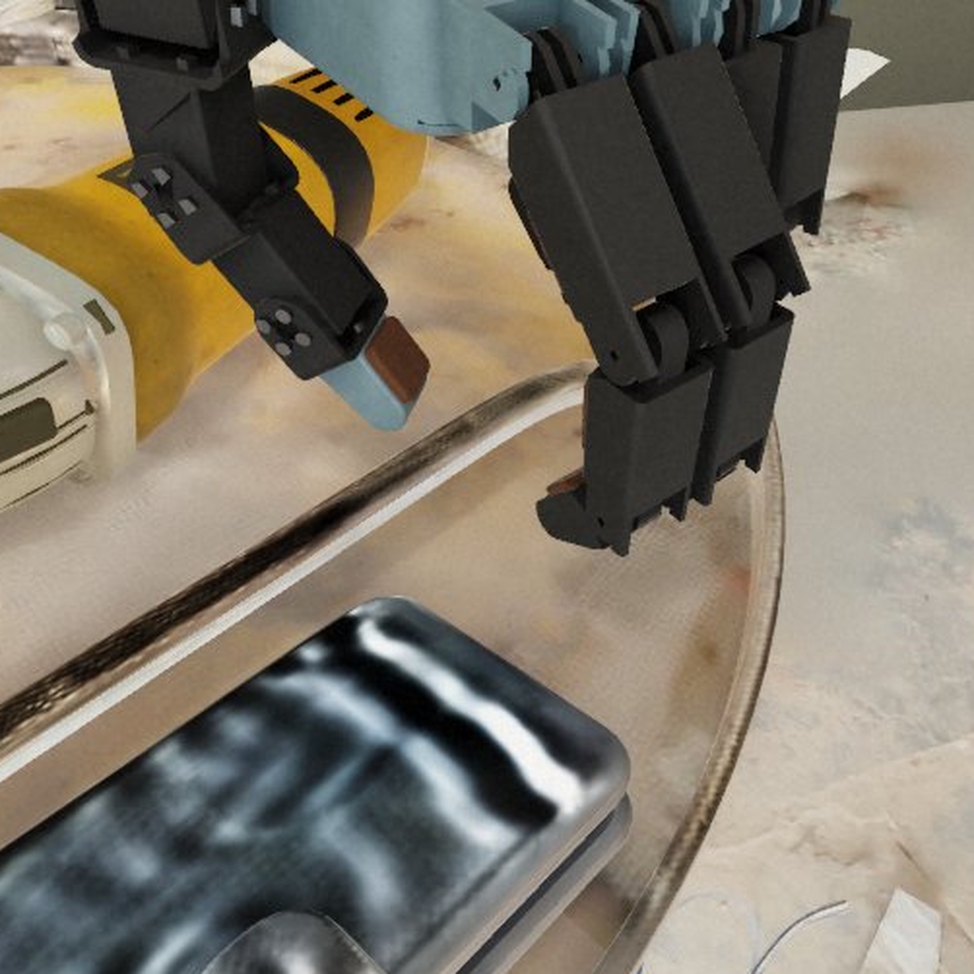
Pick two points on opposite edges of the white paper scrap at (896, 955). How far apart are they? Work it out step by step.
True size ~ 8.2 cm
Edge pixels: (871, 944), (936, 973)
Size in the image = sqrt((936 - 871)**2 + (973 - 944)**2) = 71 px
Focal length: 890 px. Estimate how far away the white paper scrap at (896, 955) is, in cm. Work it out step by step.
Depth = focal length * true size / size in the image = 890 * 8.2 / 71 = 102.8 cm
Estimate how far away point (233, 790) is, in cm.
18.5
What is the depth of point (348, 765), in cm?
18.8
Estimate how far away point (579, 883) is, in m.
0.18
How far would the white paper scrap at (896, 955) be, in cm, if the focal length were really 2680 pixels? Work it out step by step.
Depth = focal length * true size / size in the image = 2680 * 8.2 / 71 = 309.5 cm
